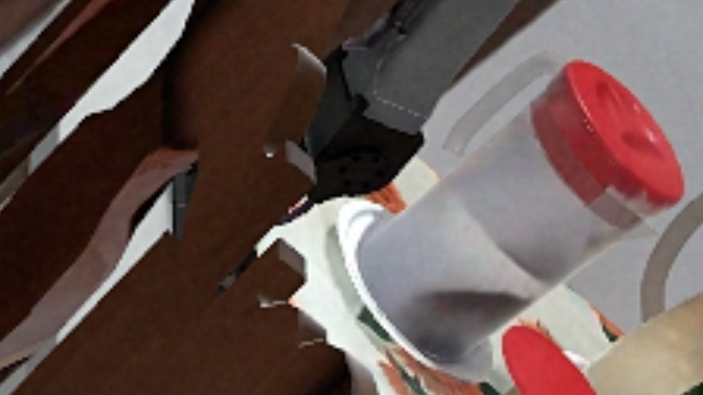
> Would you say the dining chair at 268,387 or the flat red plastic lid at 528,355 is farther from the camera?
The flat red plastic lid is more distant.
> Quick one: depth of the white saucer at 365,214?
It's roughly 401 cm from the lens.
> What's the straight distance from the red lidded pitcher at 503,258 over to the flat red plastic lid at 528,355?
Close to 20 cm.
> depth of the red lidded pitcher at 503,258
It's about 391 cm away.
